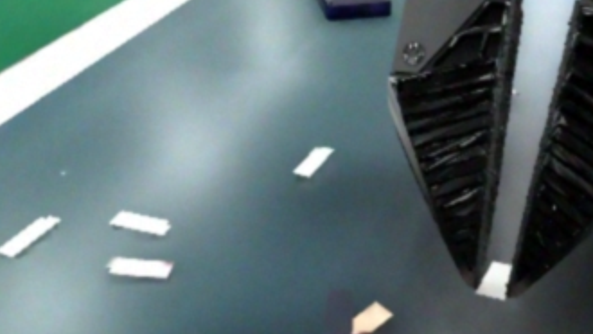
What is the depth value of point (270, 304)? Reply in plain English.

The scene depth at point (270, 304) is 21.5 cm.

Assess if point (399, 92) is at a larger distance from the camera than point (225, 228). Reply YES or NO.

NO.

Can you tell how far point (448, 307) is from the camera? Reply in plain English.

Point (448, 307) has a depth from the camera of 20.8 cm.

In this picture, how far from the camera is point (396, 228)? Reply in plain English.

From where the picture was taken, point (396, 228) is about 24.3 cm away.

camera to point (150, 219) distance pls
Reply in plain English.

Relative to the camera, point (150, 219) sits at a depth of 25.3 cm.

